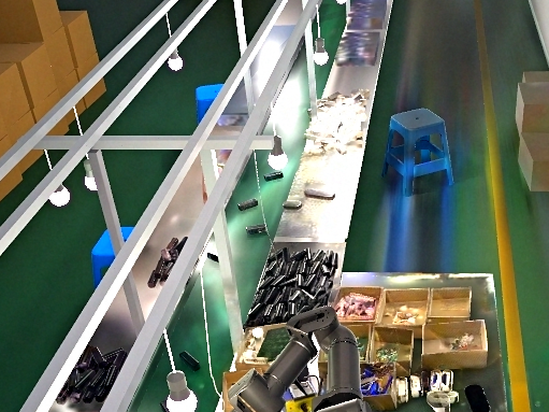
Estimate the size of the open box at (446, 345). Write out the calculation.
Physical size ≈ 23.0 cm
Endpoints: (422, 347), (486, 343)
Size in pixels = √((486 − 422)² + (347 − 343)²) = 64 px
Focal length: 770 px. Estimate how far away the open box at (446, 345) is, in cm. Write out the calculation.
Depth = focal length × physical size ÷ size in pixels = 770 × 23.0 ÷ 64 = 276.7 cm
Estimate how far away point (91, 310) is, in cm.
160.4
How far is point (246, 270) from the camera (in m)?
3.31
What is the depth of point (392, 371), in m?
2.67
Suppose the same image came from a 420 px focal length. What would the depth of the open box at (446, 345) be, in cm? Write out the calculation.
Depth = focal length × physical size ÷ size in pixels = 420 × 23.0 ÷ 64 = 150.9 cm
